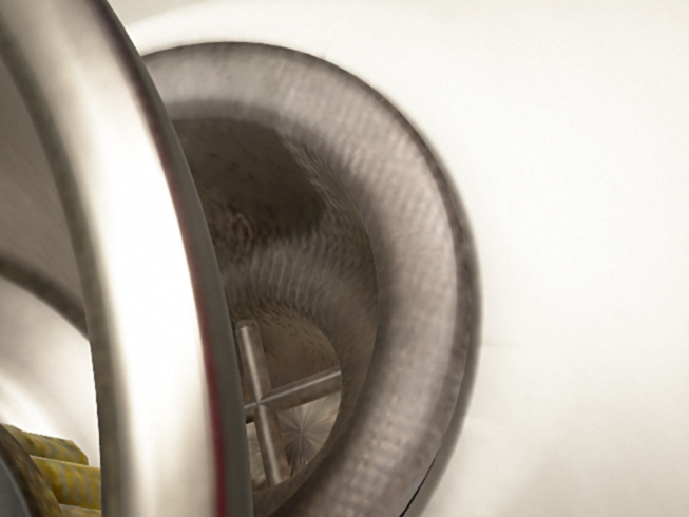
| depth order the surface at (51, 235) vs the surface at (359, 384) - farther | The surface at (359, 384) |
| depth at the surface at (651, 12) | 18.9 cm |
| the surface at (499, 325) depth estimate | 17.7 cm |
